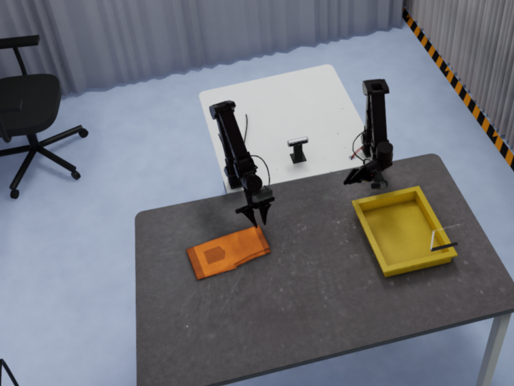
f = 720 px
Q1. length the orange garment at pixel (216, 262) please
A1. ~0.31 m

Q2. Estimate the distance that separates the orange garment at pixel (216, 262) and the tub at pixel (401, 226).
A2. ~0.73 m

